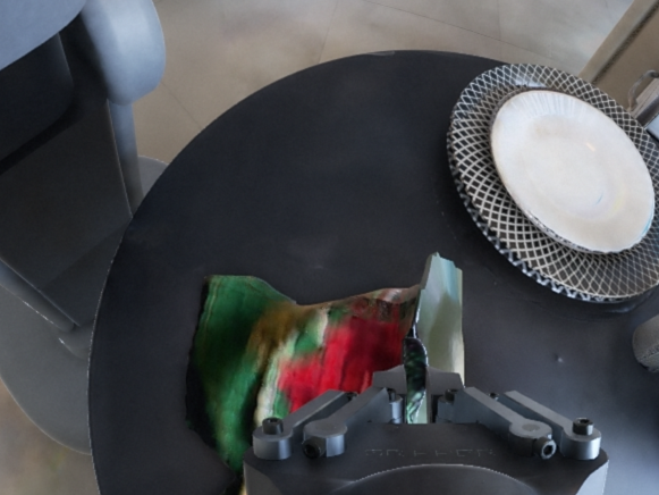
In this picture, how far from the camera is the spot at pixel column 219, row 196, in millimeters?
408 mm
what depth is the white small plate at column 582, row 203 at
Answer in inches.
17.2 in
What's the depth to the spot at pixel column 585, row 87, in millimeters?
503 mm
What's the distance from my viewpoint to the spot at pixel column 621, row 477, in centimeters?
34.6 cm
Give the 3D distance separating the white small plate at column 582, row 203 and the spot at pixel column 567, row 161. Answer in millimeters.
49 mm
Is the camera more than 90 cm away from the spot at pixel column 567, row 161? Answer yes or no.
No
